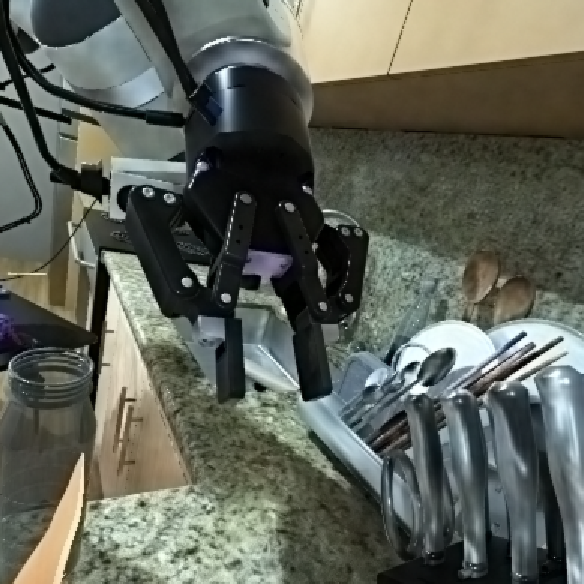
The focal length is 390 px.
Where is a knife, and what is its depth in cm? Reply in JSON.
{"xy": [418, 404], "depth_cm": 28.1}
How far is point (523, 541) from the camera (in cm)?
23.3
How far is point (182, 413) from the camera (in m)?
0.62
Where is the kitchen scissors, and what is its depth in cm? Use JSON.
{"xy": [397, 452], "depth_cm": 32.2}
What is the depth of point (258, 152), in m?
0.20
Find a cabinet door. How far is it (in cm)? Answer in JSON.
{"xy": [161, 455], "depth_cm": 76.7}
